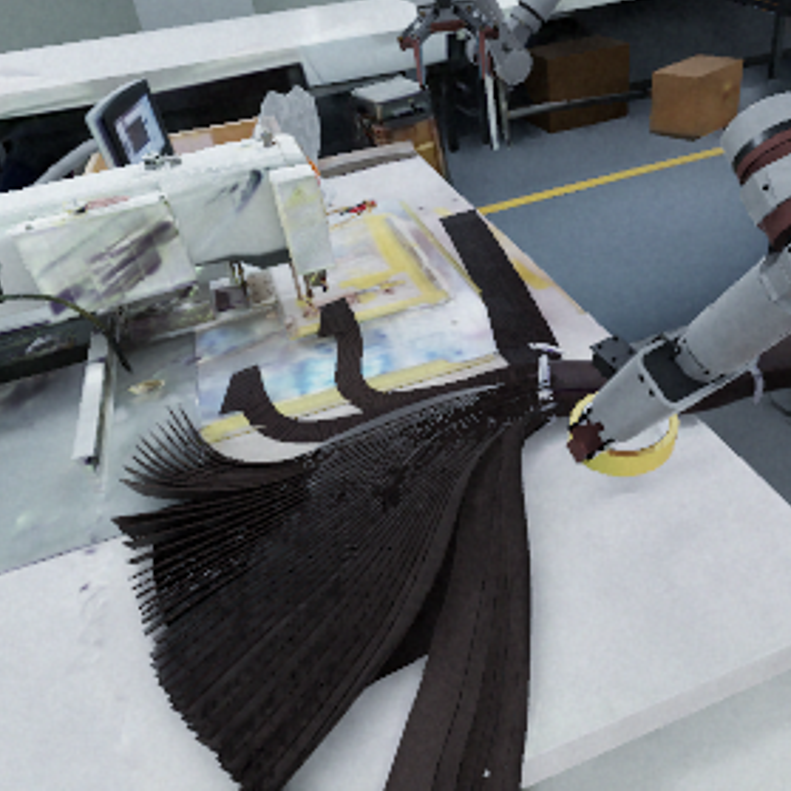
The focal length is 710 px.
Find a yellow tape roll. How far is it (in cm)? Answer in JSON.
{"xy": [613, 460], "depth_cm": 60.8}
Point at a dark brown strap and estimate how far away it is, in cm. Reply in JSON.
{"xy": [347, 324], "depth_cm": 99.5}
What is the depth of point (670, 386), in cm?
44.6
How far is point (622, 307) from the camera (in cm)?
247.5
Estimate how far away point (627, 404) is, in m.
0.474
